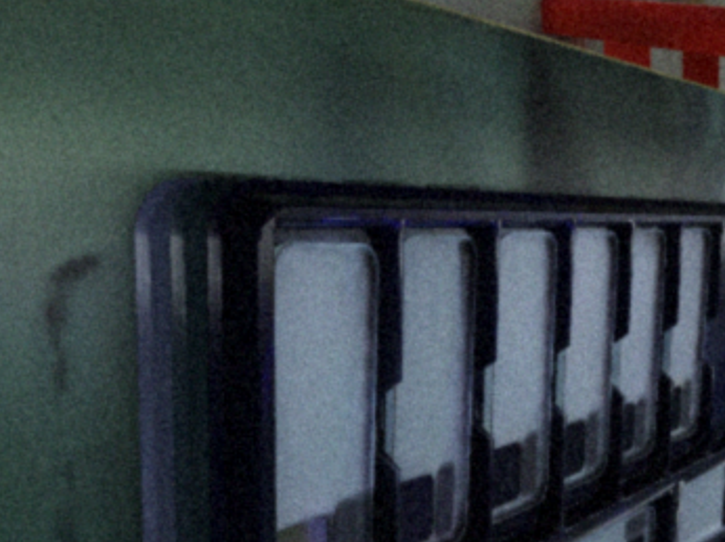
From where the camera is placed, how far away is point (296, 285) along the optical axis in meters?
0.361

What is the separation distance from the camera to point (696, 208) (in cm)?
64.5

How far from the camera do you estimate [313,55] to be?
1.375ft

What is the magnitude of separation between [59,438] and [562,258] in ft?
0.822

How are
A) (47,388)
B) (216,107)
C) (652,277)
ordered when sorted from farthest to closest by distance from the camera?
1. (652,277)
2. (216,107)
3. (47,388)

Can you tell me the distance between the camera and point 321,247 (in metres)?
0.369

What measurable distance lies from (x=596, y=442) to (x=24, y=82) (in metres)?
0.345

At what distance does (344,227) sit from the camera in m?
0.380

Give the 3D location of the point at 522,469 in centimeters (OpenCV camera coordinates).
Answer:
(7.5, 9.4, 49.0)

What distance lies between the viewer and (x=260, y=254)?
0.331 metres

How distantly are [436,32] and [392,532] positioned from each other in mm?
222

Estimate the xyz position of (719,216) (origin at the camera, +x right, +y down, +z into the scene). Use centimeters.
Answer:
(22.0, -3.5, 64.1)

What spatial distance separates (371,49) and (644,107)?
269 millimetres

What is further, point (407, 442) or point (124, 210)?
point (407, 442)

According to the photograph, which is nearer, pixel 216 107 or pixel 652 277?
pixel 216 107

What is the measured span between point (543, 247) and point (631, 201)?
0.104 metres

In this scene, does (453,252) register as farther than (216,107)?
Yes

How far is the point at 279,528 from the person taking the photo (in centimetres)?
35.9

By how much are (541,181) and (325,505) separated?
0.249 meters

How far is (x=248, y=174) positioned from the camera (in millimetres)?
395

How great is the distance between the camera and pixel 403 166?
466 mm

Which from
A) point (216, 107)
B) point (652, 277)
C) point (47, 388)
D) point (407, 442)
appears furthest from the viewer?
point (652, 277)

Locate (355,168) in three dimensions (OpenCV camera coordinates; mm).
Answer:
(-2, -41, 441)
